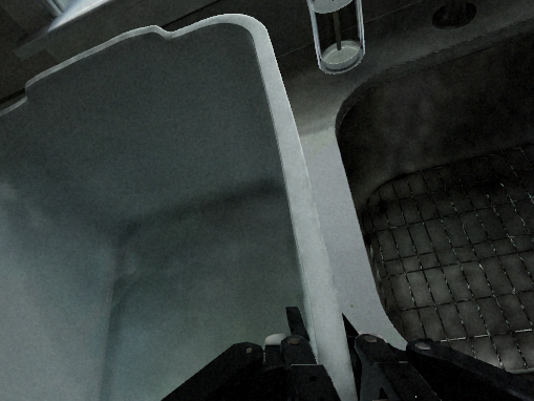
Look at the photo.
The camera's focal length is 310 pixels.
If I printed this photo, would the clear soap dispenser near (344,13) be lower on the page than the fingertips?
no
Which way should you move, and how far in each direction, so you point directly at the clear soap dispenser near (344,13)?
right by 83 millimetres and up by 284 millimetres
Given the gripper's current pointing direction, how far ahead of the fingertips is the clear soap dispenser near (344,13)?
268 millimetres
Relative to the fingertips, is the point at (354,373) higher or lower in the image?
lower
